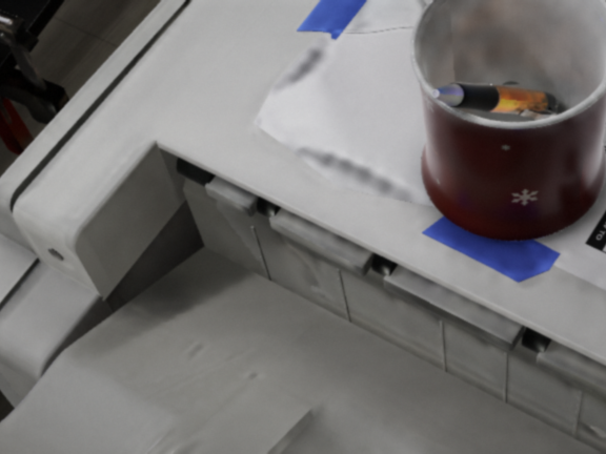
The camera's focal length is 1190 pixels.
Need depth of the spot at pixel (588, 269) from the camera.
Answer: ~22.1 in
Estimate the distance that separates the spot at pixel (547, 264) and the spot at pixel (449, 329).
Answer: ~3.0 in
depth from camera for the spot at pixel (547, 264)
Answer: ~22.2 in
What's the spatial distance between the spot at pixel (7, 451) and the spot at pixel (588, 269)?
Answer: ~11.7 in
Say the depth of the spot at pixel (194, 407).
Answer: ~24.0 in
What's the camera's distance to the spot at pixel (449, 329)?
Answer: ~24.4 in
